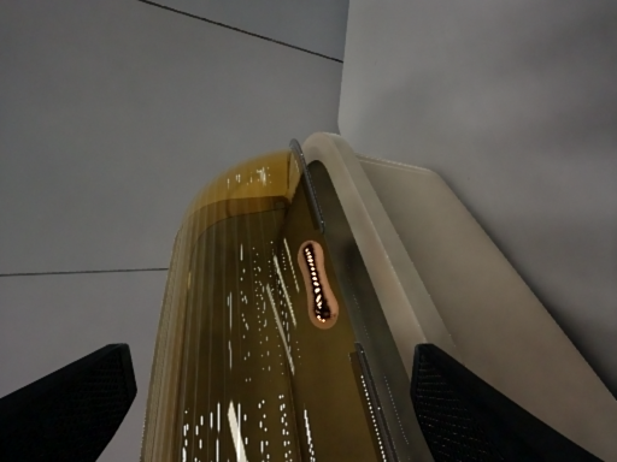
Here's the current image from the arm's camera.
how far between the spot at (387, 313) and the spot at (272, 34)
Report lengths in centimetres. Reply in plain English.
Measured point to point, the spot at (387, 313) and the spot at (272, 34) are 48.1 centimetres apart.
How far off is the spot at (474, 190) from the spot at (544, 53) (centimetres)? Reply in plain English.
The spot at (544, 53) and the spot at (474, 190) sit about 10.5 centimetres from each other.
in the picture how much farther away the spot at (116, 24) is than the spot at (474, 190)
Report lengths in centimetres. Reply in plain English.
Depth-wise, the spot at (116, 24) exceeds the spot at (474, 190) by 11.6 centimetres.
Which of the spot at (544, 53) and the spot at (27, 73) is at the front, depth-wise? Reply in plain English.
Of the spot at (544, 53) and the spot at (27, 73), the camera is closer to the spot at (544, 53).
